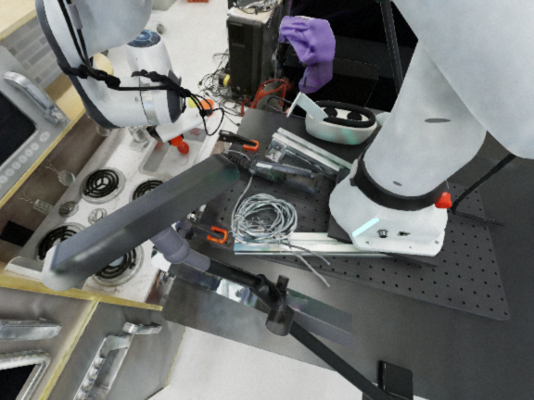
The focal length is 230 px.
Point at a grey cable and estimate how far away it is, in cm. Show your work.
Pixel: (260, 202)
Edges: (236, 211), (293, 232)
Apparent span = √((293 − 236)² + (232 − 211)²) = 61 px
Actual span ≈ 12.4 cm
Depth = focal length × actual span / apparent span = 230 × 12.4 / 61 = 46.8 cm
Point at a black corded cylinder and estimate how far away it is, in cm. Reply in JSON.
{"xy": [294, 178], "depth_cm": 51.3}
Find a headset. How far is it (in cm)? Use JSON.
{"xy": [346, 120], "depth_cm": 57.9}
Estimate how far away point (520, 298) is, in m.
0.462
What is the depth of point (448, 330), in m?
0.432
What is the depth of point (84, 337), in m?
0.401
